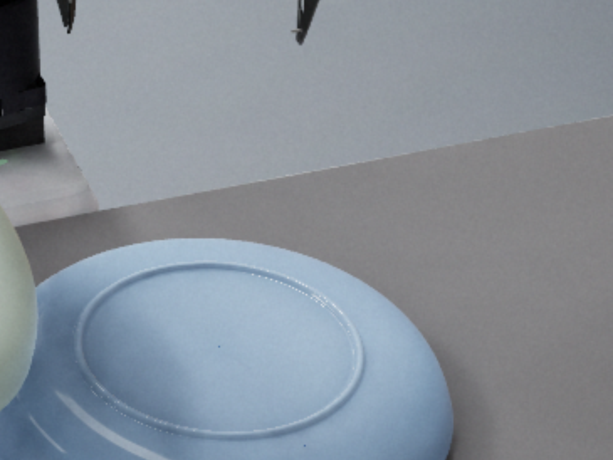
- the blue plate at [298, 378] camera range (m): 1.22
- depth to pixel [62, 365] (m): 1.21
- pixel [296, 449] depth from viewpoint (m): 1.18
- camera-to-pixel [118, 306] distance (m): 1.25
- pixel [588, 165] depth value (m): 1.42
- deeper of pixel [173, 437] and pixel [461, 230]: pixel [461, 230]
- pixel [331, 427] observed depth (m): 1.20
